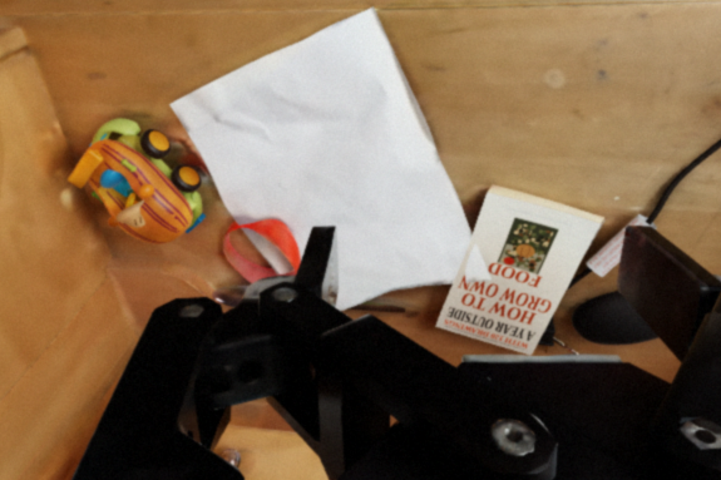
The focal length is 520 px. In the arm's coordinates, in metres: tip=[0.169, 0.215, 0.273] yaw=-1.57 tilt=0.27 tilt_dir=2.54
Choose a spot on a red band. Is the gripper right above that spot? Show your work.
Red band: at (278, 237)
Going straight down, the gripper lands at: (470, 21)
Error right in the picture ≈ -0.170 m
Error up in the picture ≈ -0.214 m
Picture right, in the arm's axes = (cos(yaw), sin(yaw)) = (cos(-1.57), sin(-1.57)) = (0.001, -1.000)
Picture up, in the arm's axes = (-sin(yaw), cos(yaw)) = (1.000, 0.001)
Move = error right × picture right + error up × picture up = -0.170 × (0.001, -1.000) + (-0.214) × (1.000, 0.001) = (-0.214, 0.170) m
Target = tip + move = (0.169, 0.215) + (-0.214, 0.170) = (-0.045, 0.385) m
Distance to move = √((-0.214)² + 0.170²) = 0.273 m
Lined up (within 0.02 m)? 0.273 ≥ 0.02, so no
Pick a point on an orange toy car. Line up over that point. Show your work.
Orange toy car: at (173, 211)
Going straight down, the gripper lands at: (470, 21)
Error right in the picture ≈ -0.258 m
Error up in the picture ≈ -0.171 m
Picture right, in the arm's axes = (cos(yaw), sin(yaw)) = (cos(-1.57), sin(-1.57)) = (0.001, -1.000)
Picture up, in the arm's axes = (-sin(yaw), cos(yaw)) = (1.000, 0.001)
Move = error right × picture right + error up × picture up = -0.258 × (0.001, -1.000) + (-0.171) × (1.000, 0.001) = (-0.171, 0.258) m
Target = tip + move = (0.169, 0.215) + (-0.171, 0.258) = (-0.002, 0.473) m
Distance to move = √((-0.171)² + 0.258²) = 0.310 m
Lined up to begin with (within 0.02 m)? 0.310 ≥ 0.02, so no
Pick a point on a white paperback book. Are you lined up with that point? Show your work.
White paperback book: at (537, 270)
Going straight down, the gripper lands at: (470, 21)
Error right in the picture ≈ 0.084 m
Error up in the picture ≈ -0.228 m
Picture right, in the arm's axes = (cos(yaw), sin(yaw)) = (cos(-1.57), sin(-1.57)) = (0.001, -1.000)
Picture up, in the arm's axes = (-sin(yaw), cos(yaw)) = (1.000, 0.001)
Move = error right × picture right + error up × picture up = 0.084 × (0.001, -1.000) + (-0.228) × (1.000, 0.001) = (-0.228, -0.084) m
Target = tip + move = (0.169, 0.215) + (-0.228, -0.084) = (-0.059, 0.131) m
Distance to move = √((-0.228)² + (-0.084)²) = 0.243 m
Lined up (within 0.02 m)? 0.243 ≥ 0.02, so no
